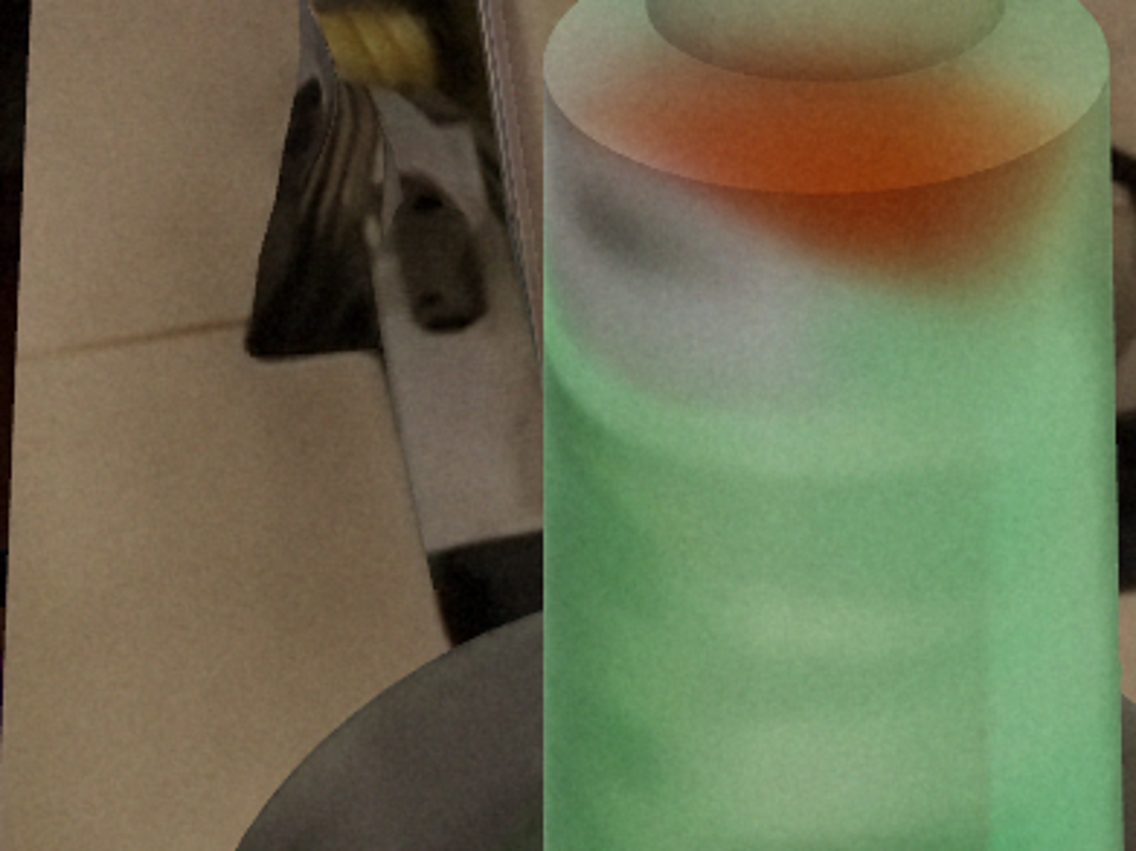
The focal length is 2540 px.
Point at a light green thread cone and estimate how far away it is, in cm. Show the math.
Location: (844, 471)
Opposite edges: (543, 505), (1117, 505)
Apparent size = 1117 - 543 = 574 px
True size: about 4.2 cm
Distance = focal length * true size / apparent size = 2540 * 4.2 / 574 = 18.6 cm
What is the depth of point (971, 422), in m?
0.170
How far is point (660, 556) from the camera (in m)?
0.177
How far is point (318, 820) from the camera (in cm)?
27.5
